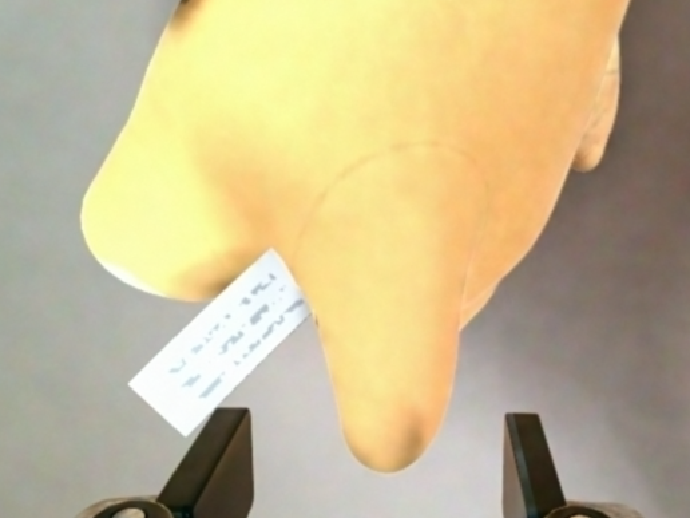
gripper nearer the yellow doll seen at (355,20) vs the point at (27,331) ... the yellow doll seen at (355,20)
the point at (64,68) lateral side relative to the gripper ... left
in-hand camera vertical offset from the gripper's centerline to the point at (64,68) ... 78mm up
